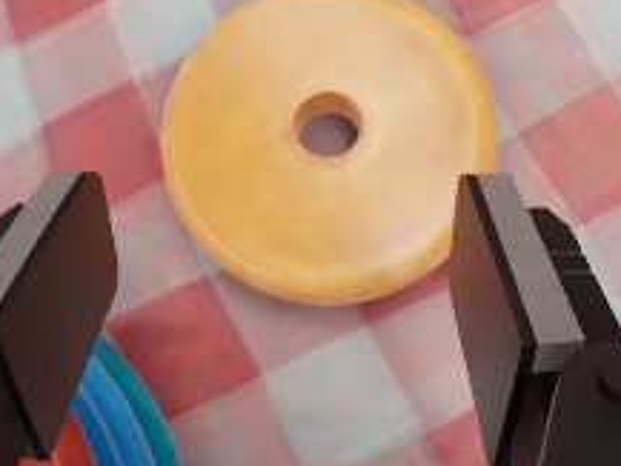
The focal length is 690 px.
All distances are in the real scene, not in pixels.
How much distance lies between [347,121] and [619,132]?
0.253ft

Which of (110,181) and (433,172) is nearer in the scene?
(433,172)

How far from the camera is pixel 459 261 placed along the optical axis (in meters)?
0.098

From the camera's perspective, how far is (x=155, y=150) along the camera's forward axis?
18.8 centimetres

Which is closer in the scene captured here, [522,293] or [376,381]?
[522,293]

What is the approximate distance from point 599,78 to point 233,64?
4.08 inches

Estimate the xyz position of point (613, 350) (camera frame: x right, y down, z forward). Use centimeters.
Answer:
(2.9, 1.2, 6.2)

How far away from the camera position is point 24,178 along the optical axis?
0.189 meters

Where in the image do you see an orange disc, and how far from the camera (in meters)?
(350, 238), 0.164 meters

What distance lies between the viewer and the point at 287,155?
0.168 meters

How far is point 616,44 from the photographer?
184 millimetres

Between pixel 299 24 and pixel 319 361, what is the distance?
3.43 inches

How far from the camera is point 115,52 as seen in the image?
194mm

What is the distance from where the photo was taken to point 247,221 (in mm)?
166

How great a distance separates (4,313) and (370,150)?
11.2 centimetres

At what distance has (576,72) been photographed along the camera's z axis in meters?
0.184

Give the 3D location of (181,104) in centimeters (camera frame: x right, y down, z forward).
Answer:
(-3.3, -3.2, 17.2)

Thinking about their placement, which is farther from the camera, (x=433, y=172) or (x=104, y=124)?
(x=104, y=124)
